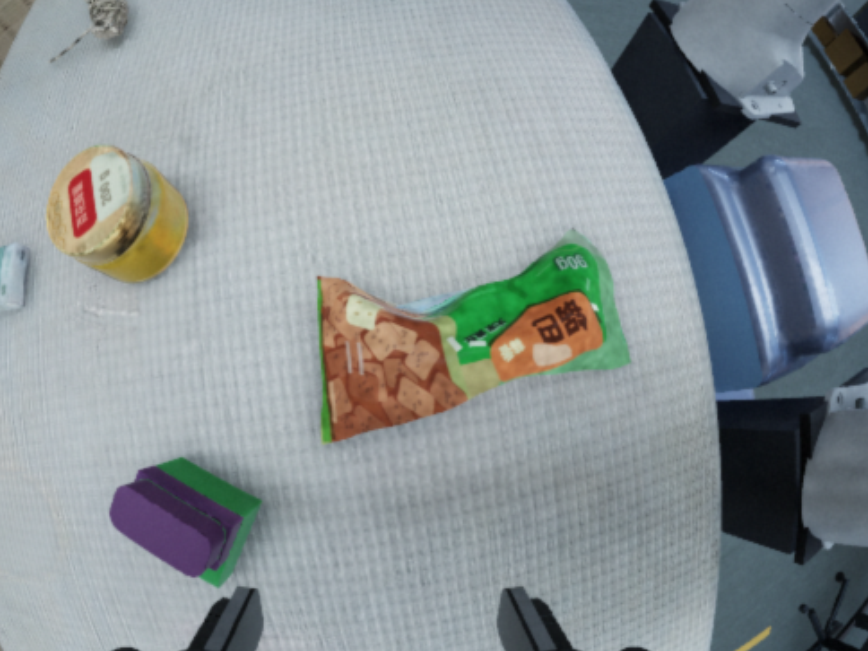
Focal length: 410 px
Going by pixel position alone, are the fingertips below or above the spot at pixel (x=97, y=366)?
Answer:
below
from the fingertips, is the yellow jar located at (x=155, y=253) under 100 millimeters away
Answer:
no
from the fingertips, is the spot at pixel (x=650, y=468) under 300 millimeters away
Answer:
yes
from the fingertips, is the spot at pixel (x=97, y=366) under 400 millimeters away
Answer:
yes
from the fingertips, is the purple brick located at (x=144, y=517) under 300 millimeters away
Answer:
yes
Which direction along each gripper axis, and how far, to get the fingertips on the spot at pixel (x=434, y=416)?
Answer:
34 millimeters to the right, then 42 millimeters up, then 127 millimeters forward
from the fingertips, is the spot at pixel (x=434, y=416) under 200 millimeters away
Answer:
yes
